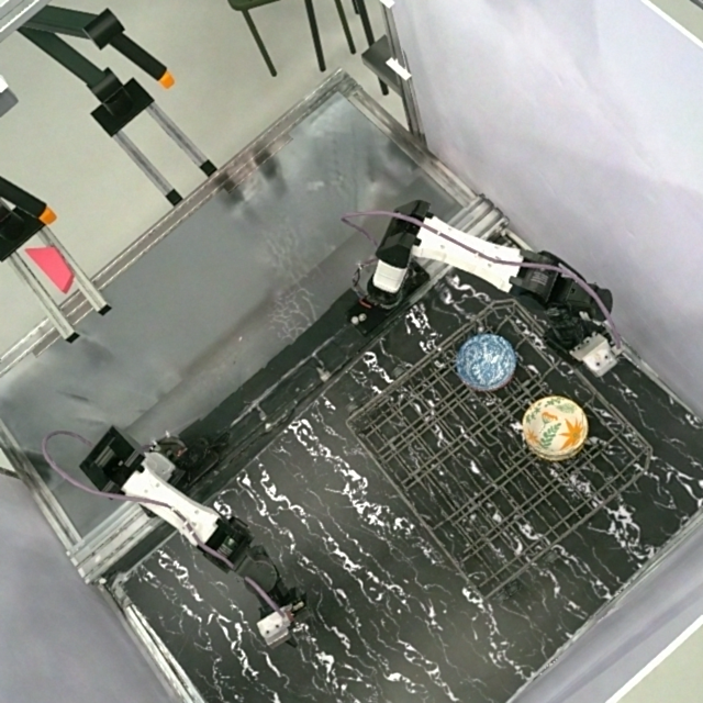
The estimated width of the blue marbled bowl at (487, 364) is 0.1 meters.
The distance from the cream bowl at (557, 422) to the dark wire dish rack at (403, 375) is 0.3 meters.
The dark wire dish rack is at a depth of 1.7 meters.
